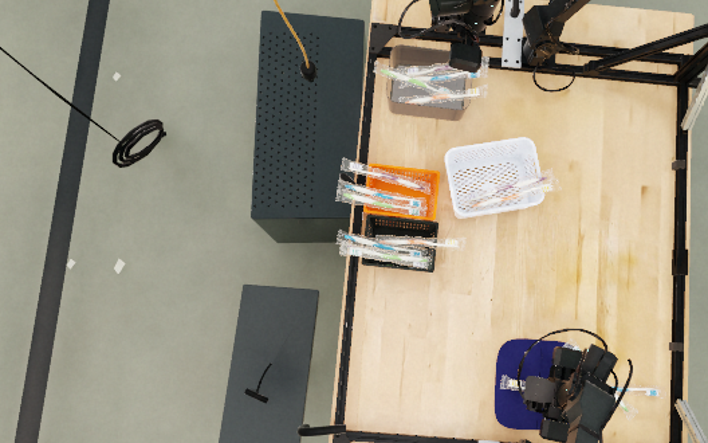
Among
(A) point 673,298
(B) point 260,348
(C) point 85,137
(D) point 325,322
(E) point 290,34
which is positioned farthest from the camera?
(C) point 85,137

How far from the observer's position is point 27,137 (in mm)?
2238

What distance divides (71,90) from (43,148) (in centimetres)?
22.8

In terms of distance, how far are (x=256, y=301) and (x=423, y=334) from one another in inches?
22.77

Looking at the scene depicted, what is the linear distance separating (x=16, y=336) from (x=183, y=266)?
0.589 meters

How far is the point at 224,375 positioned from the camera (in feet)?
6.639

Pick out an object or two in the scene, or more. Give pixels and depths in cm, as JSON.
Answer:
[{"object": "orange basket", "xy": [393, 188], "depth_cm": 135.2}, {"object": "black basket", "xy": [433, 227], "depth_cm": 129.1}, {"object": "white basket", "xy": [522, 144], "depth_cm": 129.1}]

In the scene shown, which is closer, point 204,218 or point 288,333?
point 288,333

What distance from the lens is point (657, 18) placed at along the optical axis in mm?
1409

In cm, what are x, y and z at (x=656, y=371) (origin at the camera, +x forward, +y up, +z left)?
(123.4, -33.3, -67.4)

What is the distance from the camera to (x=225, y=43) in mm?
2277

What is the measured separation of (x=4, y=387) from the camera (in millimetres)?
2057

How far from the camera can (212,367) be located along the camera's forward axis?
6.666 feet

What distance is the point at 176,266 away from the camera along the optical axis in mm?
2112

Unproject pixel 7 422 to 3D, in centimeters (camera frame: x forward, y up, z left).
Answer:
(203.2, -66.9, 113.6)

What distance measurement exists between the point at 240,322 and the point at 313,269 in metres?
0.466

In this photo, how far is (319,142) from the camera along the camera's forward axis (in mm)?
1757

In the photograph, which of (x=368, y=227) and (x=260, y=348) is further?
(x=260, y=348)
